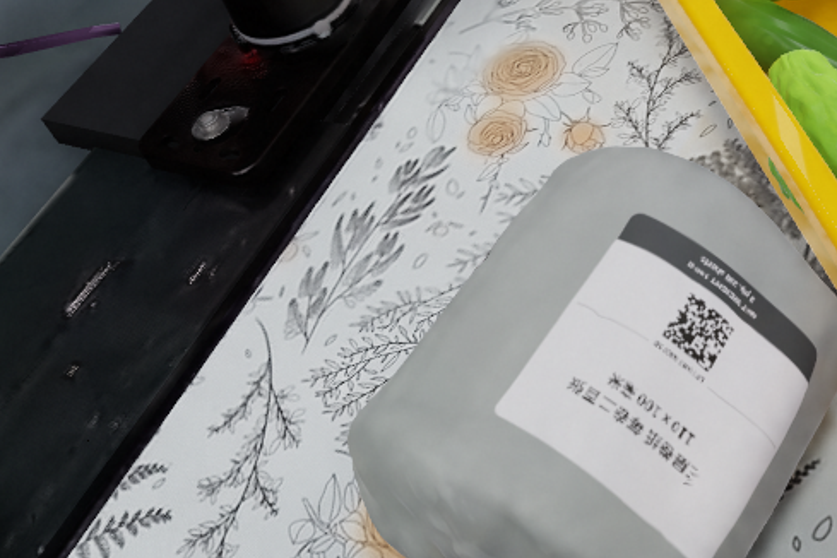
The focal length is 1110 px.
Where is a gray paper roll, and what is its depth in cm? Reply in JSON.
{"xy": [591, 524], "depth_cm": 25.8}
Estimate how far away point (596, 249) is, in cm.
29.9
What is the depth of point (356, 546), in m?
0.369
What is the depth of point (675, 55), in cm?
49.9
